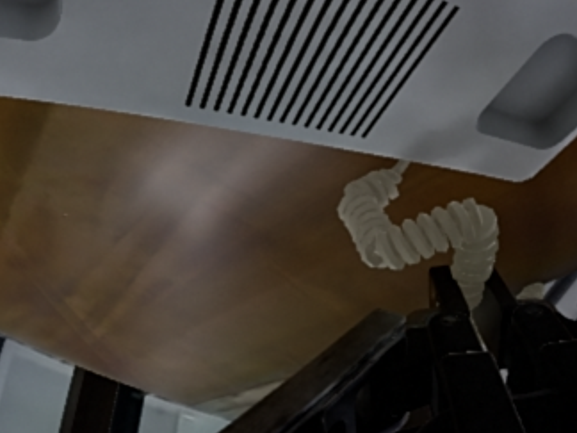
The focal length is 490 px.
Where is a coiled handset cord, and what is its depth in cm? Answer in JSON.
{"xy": [465, 237], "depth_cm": 13.6}
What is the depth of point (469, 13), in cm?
10.0
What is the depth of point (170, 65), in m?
0.10
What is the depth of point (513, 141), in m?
0.14
